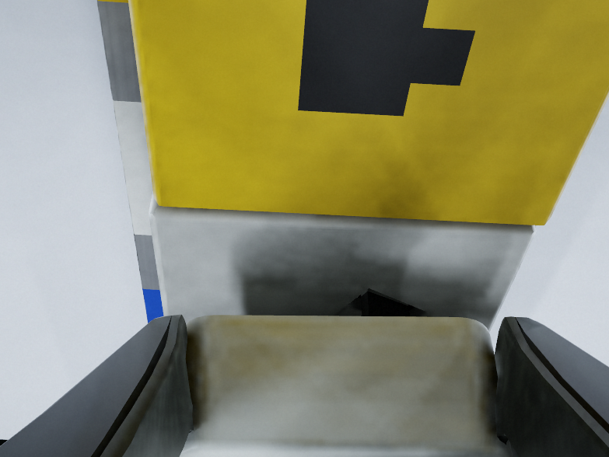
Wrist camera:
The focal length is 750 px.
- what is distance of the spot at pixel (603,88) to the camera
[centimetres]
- The depth is 6.8 cm.
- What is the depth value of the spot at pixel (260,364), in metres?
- Estimated at 0.078 m.
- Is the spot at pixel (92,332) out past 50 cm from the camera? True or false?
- false
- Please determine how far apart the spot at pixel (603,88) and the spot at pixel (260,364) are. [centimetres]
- Best guess: 4.3 cm.
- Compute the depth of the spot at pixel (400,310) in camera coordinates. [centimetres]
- Estimated at 9.5 cm.
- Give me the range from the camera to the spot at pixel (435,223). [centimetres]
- About 8.4 cm from the camera.
